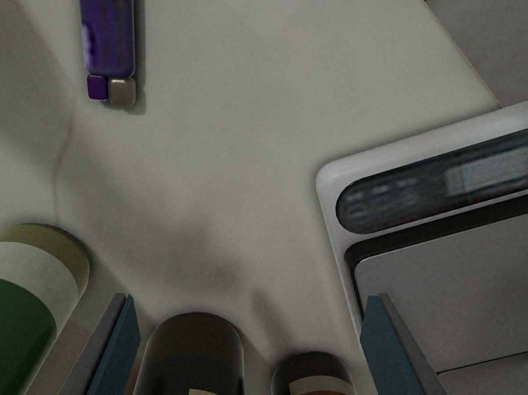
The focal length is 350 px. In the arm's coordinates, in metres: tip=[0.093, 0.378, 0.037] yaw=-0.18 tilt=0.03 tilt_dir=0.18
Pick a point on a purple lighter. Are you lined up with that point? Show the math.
Purple lighter: at (115, 60)
Where the gripper would land: (244, 189)
Offset right in the picture ~ -0.063 m
Offset up in the picture ~ 0.076 m
Picture right, in the arm's axes = (cos(yaw), sin(yaw)) = (cos(-0.18), sin(-0.18)) = (0.984, -0.179)
Picture up, in the arm's axes = (-sin(yaw), cos(yaw)) = (0.179, 0.984)
Move = offset right * picture right + offset up * picture up = -0.063 * (0.984, -0.179) + 0.076 * (0.179, 0.984) = (-0.048, 0.086) m
Target = tip + move = (0.093, 0.378) + (-0.048, 0.086) = (0.045, 0.464) m
Distance to move = sqrt((-0.048)**2 + 0.086**2) = 0.098 m
Lined up (within 0.02 m)? 0.098 >= 0.02, so no
